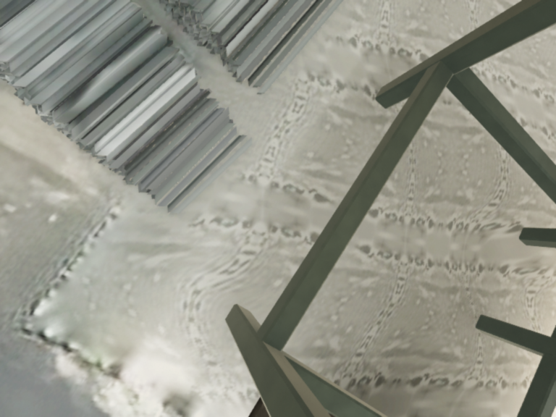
**Question:** Range to the spot at (174, 77), in mm? Tell me briefly.
**Answer:** Estimated at 579 millimeters.

**Question:** How much farther off is the stacked long grey strips at (281, 26) than the spot at (118, 50), in mm? Tell me briefly.
**Answer:** Something like 186 millimeters.

**Question:** How far does the spot at (135, 9) sit from the stacked long grey strips at (281, 26), in mm? Answer in a sentence.
**Answer:** My estimate is 323 millimeters.

**Question:** Which sits in front relative to the camera, the spot at (105, 137) or the spot at (148, 191)? Answer in a sentence.
**Answer:** The spot at (105, 137) is nearer the lens.

**Question:** Is the spot at (197, 182) at less than 1000 millimeters from the camera? Reply YES or NO.
**Answer:** YES.

**Question:** Camera distance of the spot at (51, 56), in mm? Answer in a sentence.
**Answer:** I'd say 484 millimeters.

